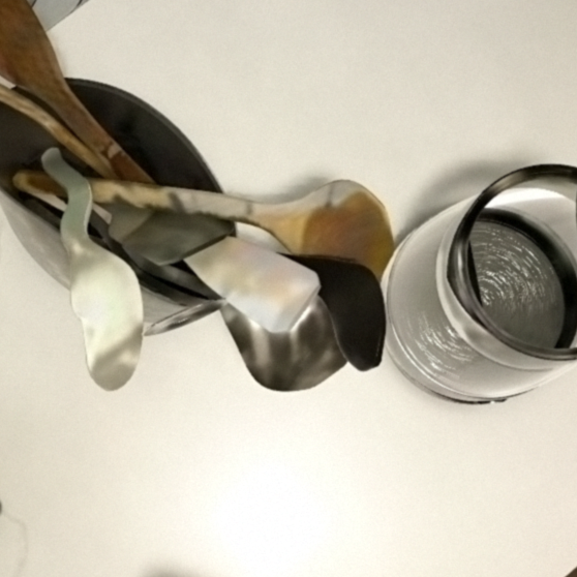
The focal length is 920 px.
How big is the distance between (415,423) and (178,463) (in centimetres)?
19.9

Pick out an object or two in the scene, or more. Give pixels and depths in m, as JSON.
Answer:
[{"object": "pale utensil", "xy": [93, 299], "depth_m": 0.608}, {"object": "black spoon", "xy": [364, 298], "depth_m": 0.543}, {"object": "wooden turner", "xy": [14, 47], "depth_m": 0.641}, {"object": "round wooden spoon", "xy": [335, 228], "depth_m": 0.614}]

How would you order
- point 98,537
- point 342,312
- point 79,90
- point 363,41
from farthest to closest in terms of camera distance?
point 363,41
point 98,537
point 79,90
point 342,312

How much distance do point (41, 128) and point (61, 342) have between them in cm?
17.6

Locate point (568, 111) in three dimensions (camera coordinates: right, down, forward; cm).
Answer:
(24.4, -15.5, 81.6)

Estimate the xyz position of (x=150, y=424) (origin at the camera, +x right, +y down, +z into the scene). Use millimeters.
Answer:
(-114, 113, 754)

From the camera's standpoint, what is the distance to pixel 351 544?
0.75 meters

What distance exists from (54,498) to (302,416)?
0.21 metres

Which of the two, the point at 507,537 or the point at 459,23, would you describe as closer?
the point at 507,537

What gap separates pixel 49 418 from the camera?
0.75 m

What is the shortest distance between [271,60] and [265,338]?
292 millimetres

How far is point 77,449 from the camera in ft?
2.45

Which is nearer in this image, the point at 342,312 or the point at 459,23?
the point at 342,312

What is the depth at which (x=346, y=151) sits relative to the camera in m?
0.80

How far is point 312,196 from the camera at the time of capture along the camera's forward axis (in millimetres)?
598

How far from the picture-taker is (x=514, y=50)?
32.40 inches

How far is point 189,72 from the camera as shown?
80.4cm

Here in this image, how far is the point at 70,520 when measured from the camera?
29.07 inches
